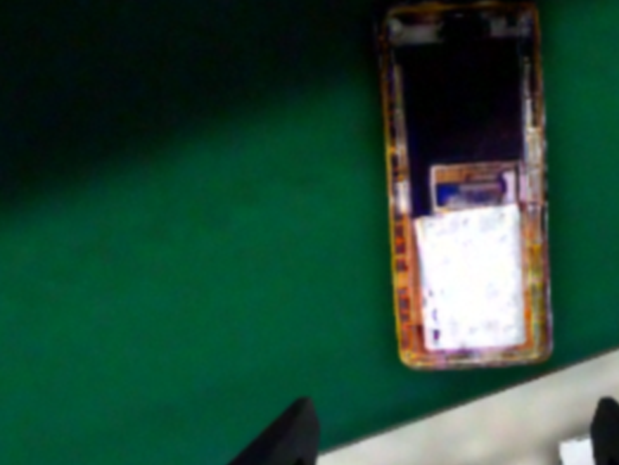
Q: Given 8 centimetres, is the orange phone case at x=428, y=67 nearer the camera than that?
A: no
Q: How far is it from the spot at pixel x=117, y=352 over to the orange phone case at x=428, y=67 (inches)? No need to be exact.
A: 6 inches
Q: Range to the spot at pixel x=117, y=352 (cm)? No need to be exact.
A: 20 centimetres
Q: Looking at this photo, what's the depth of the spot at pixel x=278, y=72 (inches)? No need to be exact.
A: 8 inches
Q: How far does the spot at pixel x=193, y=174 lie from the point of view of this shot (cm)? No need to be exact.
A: 20 centimetres
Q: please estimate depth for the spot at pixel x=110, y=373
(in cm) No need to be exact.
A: 20 centimetres
